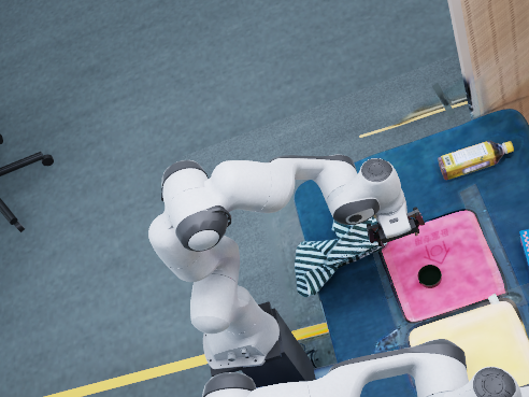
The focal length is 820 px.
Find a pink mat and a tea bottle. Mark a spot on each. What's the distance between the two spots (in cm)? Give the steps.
Pink mat: at (476, 265), depth ≈ 225.0 cm
Tea bottle: at (494, 154), depth ≈ 235.5 cm
Gap in the image plane ≈ 31.7 cm
Depth gap = 235.5 − 225.0 = 10.5 cm
Total distance = √(gap in the image plane² + depth gap²) = √(31.7² + 10.5²) = 33.4 cm
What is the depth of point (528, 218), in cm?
228.2
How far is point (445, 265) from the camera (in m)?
2.279
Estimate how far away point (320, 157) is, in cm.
197.4
